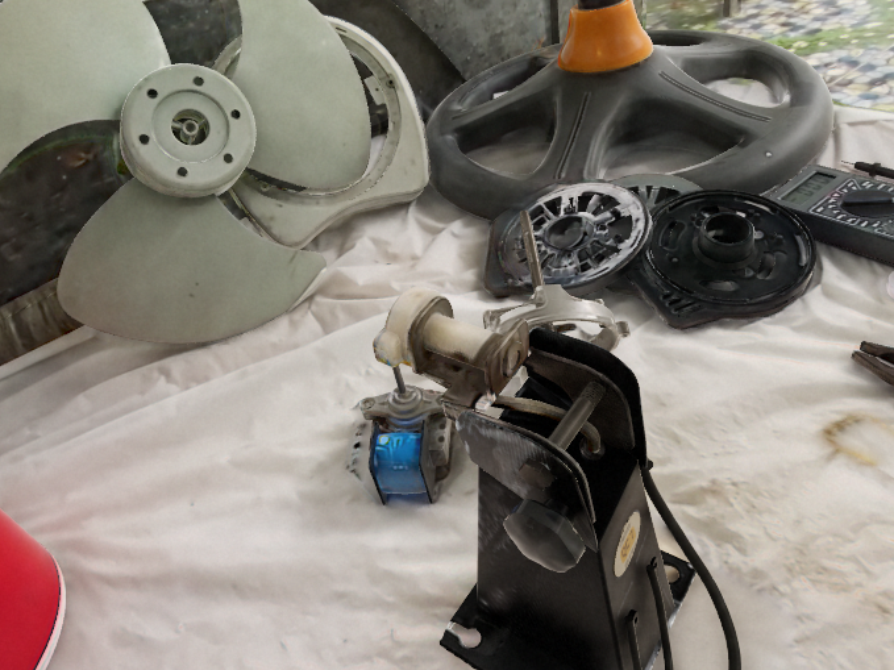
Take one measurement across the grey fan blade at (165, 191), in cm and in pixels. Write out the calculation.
Real size: about 28.0 cm
Opposite edges: (161, 35), (169, 343)
Size in pixels = sqrt((169 - 161)^2 + (343 - 35)^2) = 308 px
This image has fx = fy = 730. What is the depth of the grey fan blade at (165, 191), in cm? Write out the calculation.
Distance = focal length * real size / size in pixels = 730 * 28.0 / 308 = 66.4 cm
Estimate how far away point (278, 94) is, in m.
0.672
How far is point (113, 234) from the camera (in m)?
0.626
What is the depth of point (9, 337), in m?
0.661
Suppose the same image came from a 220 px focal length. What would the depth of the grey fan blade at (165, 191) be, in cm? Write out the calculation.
Distance = focal length * real size / size in pixels = 220 * 28.0 / 308 = 20.0 cm
